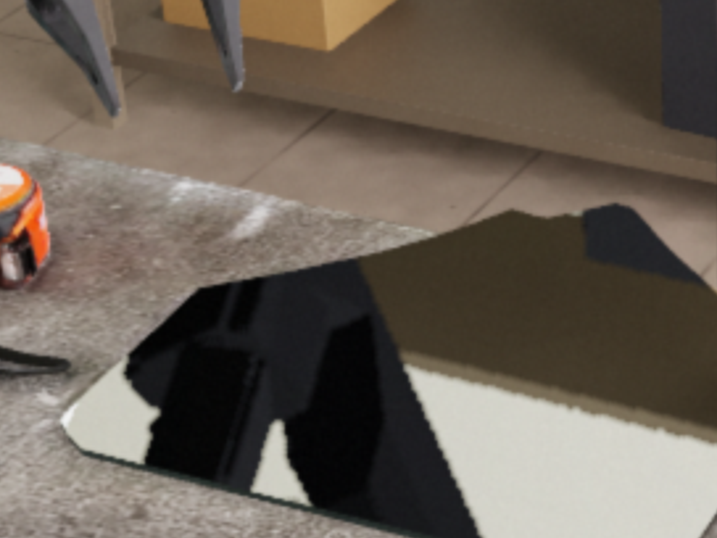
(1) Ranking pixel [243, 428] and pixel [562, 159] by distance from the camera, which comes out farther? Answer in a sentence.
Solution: Between pixel [243, 428] and pixel [562, 159], the greater distance from the camera belongs to pixel [562, 159].
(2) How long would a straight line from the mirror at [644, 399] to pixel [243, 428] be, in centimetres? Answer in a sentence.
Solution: Measured in 3D, the distance from the mirror at [644, 399] to pixel [243, 428] is 17.9 centimetres.
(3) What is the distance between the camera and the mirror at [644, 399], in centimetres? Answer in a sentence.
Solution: From where the picture was taken, the mirror at [644, 399] is about 106.4 centimetres away.
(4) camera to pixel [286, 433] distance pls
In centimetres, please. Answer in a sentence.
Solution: In camera coordinates, pixel [286, 433] has a depth of 106.5 centimetres.
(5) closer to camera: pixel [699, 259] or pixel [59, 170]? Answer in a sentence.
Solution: Comparing pixel [699, 259] and pixel [59, 170], the smaller distance from the camera belongs to pixel [59, 170].
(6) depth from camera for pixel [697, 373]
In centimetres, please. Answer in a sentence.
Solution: Pixel [697, 373] is at a depth of 107.9 centimetres.
